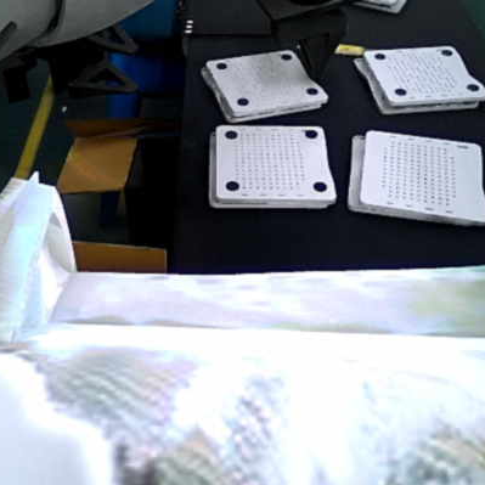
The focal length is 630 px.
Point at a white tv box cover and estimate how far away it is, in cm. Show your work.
Position in the image: (443, 175)
Endpoints: (362, 169), (482, 185)
Size in the image = √((482 - 362)² + (185 - 169)²) = 121 px
Real size ≈ 10.2 cm
Distance = focal length · real size / size in the image = 630 · 10.2 / 121 = 53.1 cm
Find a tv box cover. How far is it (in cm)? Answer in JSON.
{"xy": [357, 157], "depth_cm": 57.4}
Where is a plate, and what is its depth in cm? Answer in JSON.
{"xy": [212, 179], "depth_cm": 55.6}
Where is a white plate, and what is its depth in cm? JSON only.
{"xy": [255, 94], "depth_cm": 63.9}
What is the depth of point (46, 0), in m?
0.319
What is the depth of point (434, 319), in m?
0.360
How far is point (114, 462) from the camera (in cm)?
23.5
